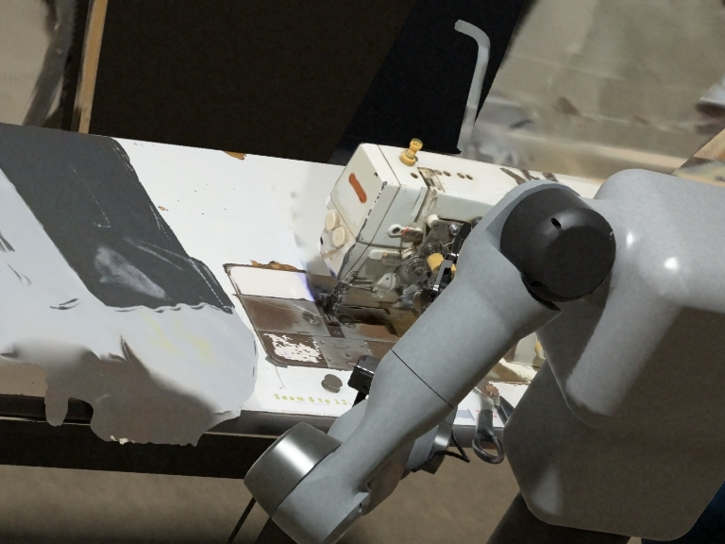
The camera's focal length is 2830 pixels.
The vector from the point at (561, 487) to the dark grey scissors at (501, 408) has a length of 0.6 metres.
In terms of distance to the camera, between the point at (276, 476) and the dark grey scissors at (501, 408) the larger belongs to the dark grey scissors at (501, 408).
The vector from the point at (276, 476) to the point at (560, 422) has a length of 0.3 metres.
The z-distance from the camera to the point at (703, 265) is 2.8 metres.
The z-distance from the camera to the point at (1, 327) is 3.2 metres.
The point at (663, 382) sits 2.9 metres from the camera.
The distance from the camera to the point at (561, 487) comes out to 3.0 metres.
